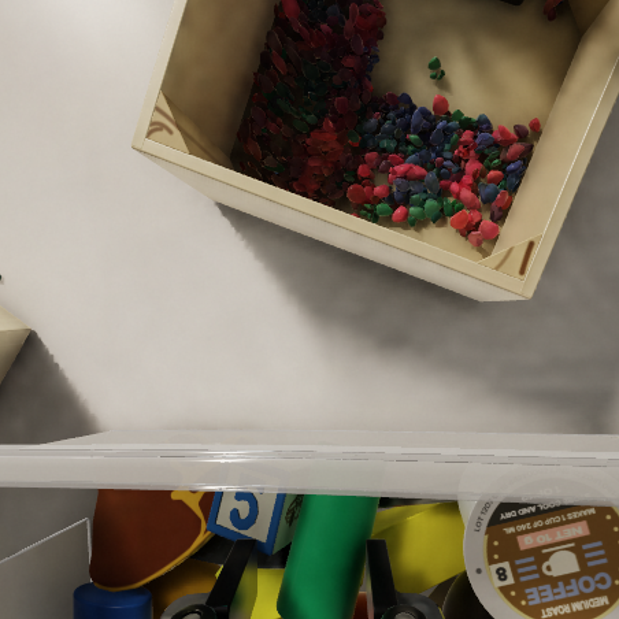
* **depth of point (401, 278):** 18.3 centimeters.
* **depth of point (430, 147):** 17.7 centimeters.
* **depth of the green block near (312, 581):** 13.1 centimeters.
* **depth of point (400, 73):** 17.9 centimeters.
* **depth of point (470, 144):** 17.1 centimeters.
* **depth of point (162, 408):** 20.4 centimeters.
